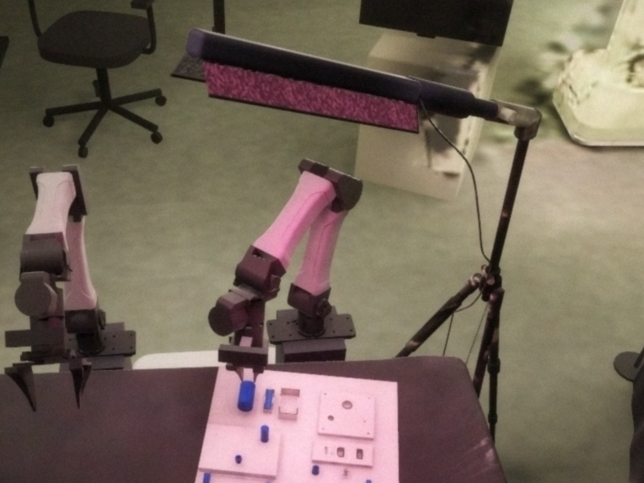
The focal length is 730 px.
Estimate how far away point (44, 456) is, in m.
1.454
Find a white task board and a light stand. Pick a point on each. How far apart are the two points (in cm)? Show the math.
White task board: at (337, 408), depth ~ 150.5 cm
Light stand: at (371, 98), depth ~ 100.3 cm
Gap across the image ~ 48.5 cm
Depth gap = 150.5 - 100.3 = 50.2 cm
Distance = sqrt(gap across the image**2 + depth gap**2) = sqrt(48.5**2 + 50.2**2) = 69.8 cm
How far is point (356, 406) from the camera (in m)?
1.508
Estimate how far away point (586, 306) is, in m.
2.770
